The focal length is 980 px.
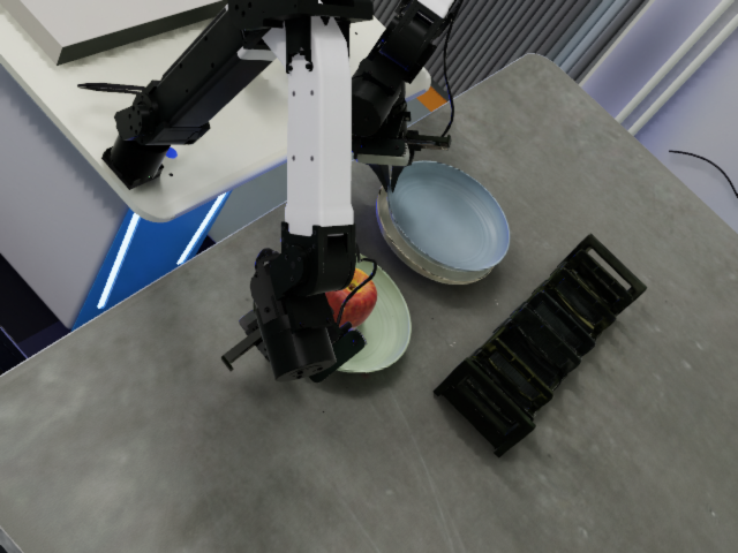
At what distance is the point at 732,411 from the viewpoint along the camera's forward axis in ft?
4.974

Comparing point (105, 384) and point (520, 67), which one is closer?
point (105, 384)

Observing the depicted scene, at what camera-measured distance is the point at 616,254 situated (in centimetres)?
162.1

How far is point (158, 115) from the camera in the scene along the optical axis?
43.64 inches

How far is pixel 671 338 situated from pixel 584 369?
224 millimetres

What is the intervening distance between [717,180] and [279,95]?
58.36 inches

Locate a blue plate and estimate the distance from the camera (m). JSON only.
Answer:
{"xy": [430, 195], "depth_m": 1.432}

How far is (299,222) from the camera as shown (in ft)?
3.012

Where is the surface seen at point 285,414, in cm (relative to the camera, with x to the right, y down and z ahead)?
(-9.6, 15.7, 112.5)

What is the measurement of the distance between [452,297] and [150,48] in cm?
54.6

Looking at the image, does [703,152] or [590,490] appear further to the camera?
[703,152]

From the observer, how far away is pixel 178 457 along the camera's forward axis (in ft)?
3.375

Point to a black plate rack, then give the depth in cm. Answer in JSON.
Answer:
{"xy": [483, 381], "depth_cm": 119.5}

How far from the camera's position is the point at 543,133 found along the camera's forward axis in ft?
5.697

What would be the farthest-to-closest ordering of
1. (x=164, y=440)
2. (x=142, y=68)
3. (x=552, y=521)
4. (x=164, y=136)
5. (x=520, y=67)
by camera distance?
(x=520, y=67)
(x=142, y=68)
(x=552, y=521)
(x=164, y=136)
(x=164, y=440)

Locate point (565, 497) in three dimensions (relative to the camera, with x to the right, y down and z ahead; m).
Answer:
(0.250, 0.280, 1.250)

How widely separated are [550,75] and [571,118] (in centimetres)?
11.1

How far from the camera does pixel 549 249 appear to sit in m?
1.543

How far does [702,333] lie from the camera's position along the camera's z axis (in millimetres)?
1602
